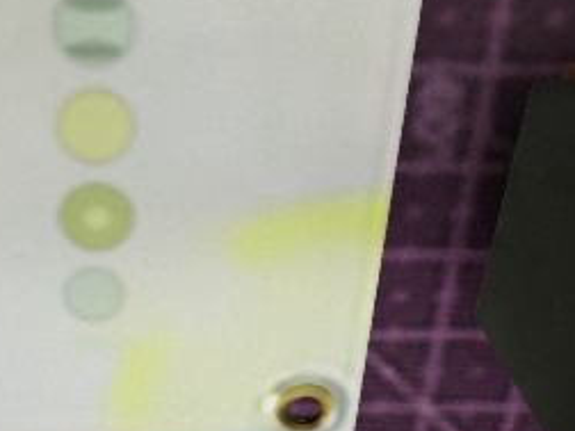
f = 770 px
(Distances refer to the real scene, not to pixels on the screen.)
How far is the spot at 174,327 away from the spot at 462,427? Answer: 1.4 inches.
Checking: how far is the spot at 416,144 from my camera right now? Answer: 3.1 inches.
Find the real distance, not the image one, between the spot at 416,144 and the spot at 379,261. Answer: 0.5 inches.
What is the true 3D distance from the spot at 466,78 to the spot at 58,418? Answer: 2.2 inches.
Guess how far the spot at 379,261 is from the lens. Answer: 3.3 inches.
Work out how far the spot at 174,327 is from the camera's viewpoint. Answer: 3.2 inches.
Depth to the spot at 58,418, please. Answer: 3.4 inches.
